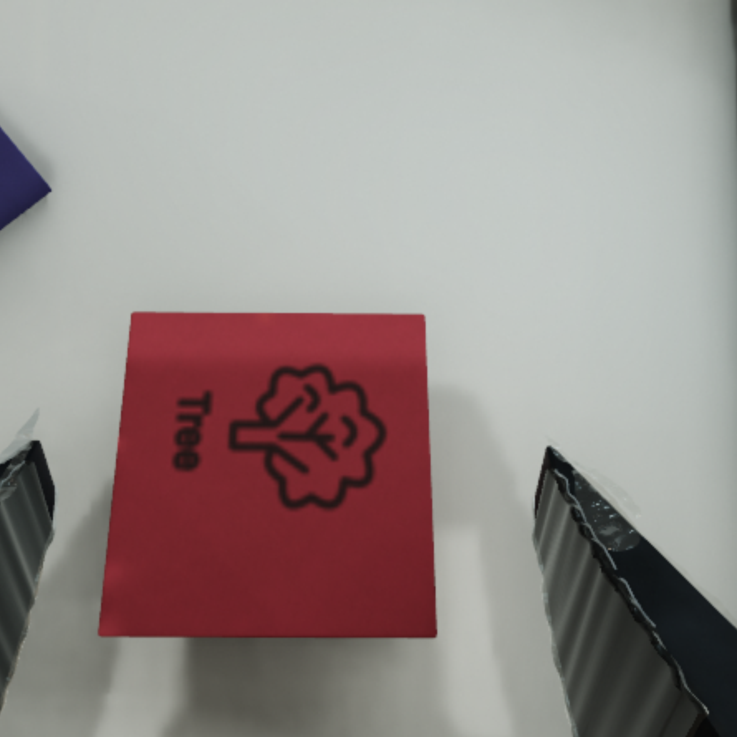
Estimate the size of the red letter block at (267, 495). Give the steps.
True span ~ 4.9 cm
Opposite edges: (267, 313), (267, 637)
Span in the image = 637 - 313 = 324 px
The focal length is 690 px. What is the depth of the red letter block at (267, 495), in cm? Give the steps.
Depth = focal length * true span / span in the image = 690 * 4.9 / 324 = 10.4 cm
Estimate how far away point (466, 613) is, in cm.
14.7
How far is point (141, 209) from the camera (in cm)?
17.7
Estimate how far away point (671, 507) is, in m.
0.154
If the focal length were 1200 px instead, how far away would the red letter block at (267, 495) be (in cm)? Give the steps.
Depth = focal length * true span / span in the image = 1200 * 4.9 / 324 = 18.1 cm
